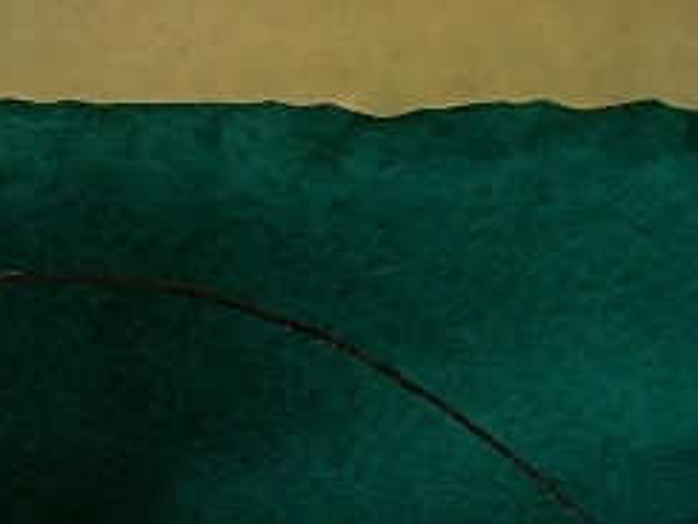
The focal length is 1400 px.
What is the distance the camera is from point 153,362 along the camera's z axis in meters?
0.086

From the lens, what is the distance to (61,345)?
8.5 cm

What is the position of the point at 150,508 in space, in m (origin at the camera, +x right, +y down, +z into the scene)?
(-0.014, 0.018, 0.101)

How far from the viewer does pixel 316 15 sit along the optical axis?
93 mm

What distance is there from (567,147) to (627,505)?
0.113 ft

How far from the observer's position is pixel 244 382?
88 mm

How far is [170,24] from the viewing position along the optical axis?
90 millimetres

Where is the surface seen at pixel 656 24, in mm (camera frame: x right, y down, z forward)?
(20, -16, 95)

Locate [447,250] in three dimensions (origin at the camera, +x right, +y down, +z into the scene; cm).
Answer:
(0.6, -0.1, 8.2)

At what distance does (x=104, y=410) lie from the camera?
89 mm

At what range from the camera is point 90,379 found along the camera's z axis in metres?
0.087

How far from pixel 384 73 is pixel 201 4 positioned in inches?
0.57

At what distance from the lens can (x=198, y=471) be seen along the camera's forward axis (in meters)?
0.096

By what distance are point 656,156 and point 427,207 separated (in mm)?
13

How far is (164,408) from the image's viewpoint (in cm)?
8.9
